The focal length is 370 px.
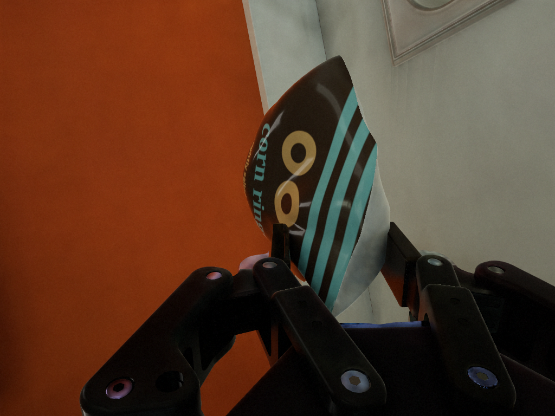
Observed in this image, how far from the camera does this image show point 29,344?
381mm

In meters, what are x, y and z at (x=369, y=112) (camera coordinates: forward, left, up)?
(0.468, -0.116, 0.120)

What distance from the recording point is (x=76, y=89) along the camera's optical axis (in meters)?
0.408

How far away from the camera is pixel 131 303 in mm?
423

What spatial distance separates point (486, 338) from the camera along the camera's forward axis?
84 mm

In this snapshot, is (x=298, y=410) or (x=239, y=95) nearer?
(x=298, y=410)

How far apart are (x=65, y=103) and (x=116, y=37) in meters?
0.098

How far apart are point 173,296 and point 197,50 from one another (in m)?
0.430

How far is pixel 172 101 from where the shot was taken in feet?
1.480

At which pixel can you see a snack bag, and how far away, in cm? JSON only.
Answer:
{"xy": [299, 141], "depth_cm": 16.7}

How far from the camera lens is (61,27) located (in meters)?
0.404

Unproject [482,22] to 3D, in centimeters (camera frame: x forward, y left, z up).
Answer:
(32.1, -17.7, 16.1)

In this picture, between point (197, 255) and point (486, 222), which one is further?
point (197, 255)

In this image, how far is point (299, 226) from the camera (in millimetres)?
155

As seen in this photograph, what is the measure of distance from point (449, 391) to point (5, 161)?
444mm

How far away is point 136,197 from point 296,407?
0.396 m

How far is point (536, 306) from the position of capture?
4.19 inches

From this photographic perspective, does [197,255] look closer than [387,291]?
Yes
